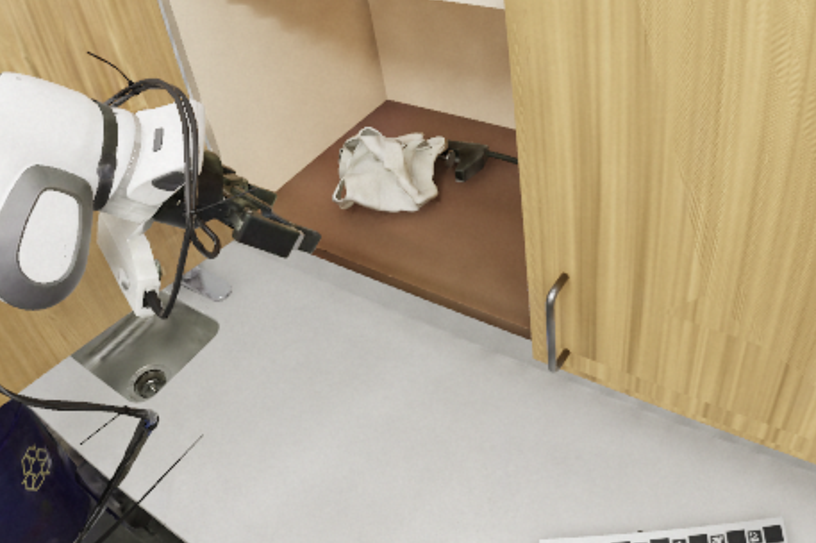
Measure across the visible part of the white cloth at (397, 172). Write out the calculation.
Actual span ≈ 11.8 cm
Edges: (339, 165), (432, 177)
Span in the image = √((432 − 339)² + (177 − 165)²) = 94 px
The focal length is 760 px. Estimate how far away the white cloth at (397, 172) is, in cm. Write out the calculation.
Distance = focal length × actual span / span in the image = 760 × 11.8 / 94 = 95.4 cm
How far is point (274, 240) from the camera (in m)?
0.65
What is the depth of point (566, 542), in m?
1.07
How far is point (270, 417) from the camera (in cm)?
136.2
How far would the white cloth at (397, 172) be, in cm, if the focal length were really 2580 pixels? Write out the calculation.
Distance = focal length × actual span / span in the image = 2580 × 11.8 / 94 = 323.9 cm
